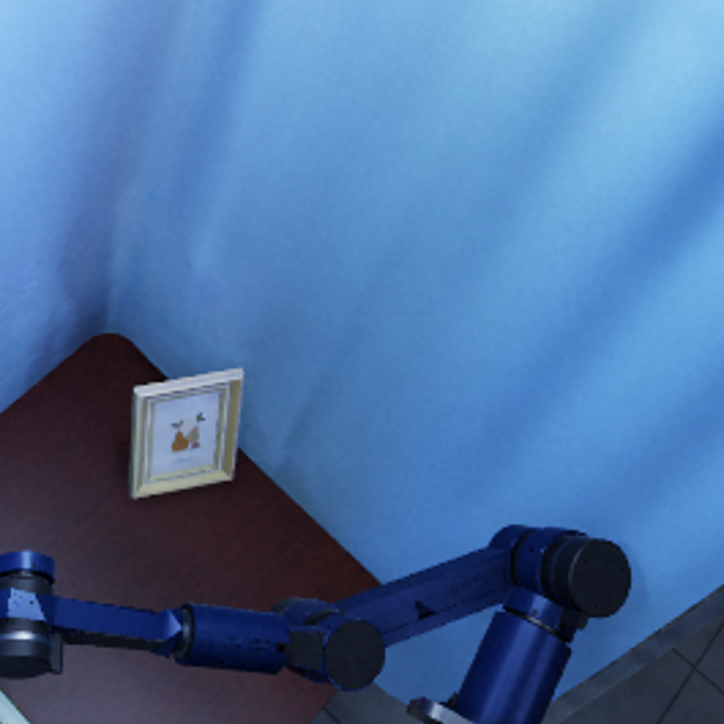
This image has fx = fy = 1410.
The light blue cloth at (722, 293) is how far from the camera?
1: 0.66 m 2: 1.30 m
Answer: 2
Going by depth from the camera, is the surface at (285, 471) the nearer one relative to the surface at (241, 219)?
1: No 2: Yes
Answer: 1
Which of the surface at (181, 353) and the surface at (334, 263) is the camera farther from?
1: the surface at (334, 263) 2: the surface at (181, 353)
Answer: 2
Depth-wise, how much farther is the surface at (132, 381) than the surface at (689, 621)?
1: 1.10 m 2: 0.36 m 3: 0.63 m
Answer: 2
